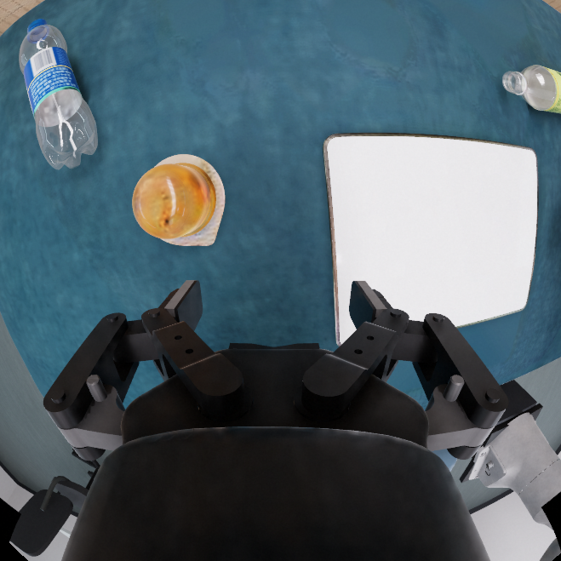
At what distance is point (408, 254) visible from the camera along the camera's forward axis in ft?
0.83

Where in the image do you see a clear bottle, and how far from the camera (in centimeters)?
(61,145), 16.7 centimeters

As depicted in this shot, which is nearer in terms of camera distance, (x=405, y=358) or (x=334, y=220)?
(x=405, y=358)

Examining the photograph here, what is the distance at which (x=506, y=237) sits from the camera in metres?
0.25

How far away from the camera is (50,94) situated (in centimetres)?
14.9

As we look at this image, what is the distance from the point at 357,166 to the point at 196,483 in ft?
0.83

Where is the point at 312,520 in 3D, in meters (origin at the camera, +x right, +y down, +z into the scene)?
(0.003, 0.023, 0.019)

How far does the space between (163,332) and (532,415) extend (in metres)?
0.71

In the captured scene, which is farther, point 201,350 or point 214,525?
point 201,350

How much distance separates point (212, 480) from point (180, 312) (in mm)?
101

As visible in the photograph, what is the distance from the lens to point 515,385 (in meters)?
0.44

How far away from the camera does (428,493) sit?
0.02 metres

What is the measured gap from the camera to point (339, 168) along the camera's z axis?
22.8cm

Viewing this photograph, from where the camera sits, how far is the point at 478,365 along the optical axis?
70 mm

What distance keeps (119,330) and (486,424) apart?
129 millimetres

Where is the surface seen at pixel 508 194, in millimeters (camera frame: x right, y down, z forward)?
(270, -98, 229)

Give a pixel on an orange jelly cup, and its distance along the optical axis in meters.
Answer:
(169, 191), 0.186 meters

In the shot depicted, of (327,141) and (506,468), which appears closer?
(327,141)

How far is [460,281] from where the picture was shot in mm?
263
